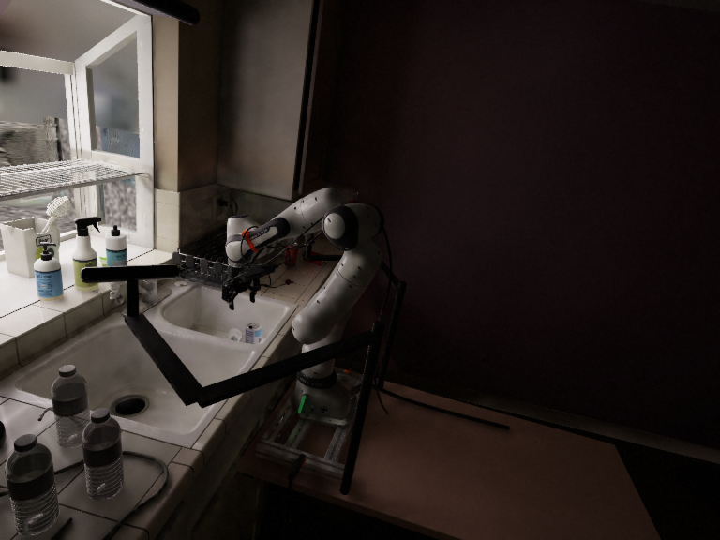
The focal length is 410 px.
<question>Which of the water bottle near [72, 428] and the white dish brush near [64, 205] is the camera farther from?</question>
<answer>the white dish brush</answer>
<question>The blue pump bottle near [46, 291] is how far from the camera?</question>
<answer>about 1.25 metres</answer>
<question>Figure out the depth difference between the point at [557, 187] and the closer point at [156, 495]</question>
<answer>about 1.46 metres</answer>
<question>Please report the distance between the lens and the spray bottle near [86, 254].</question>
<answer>about 1.32 metres</answer>
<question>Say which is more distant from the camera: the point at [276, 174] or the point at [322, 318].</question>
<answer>the point at [276, 174]</answer>
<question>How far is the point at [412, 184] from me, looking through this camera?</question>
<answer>about 2.42 metres</answer>
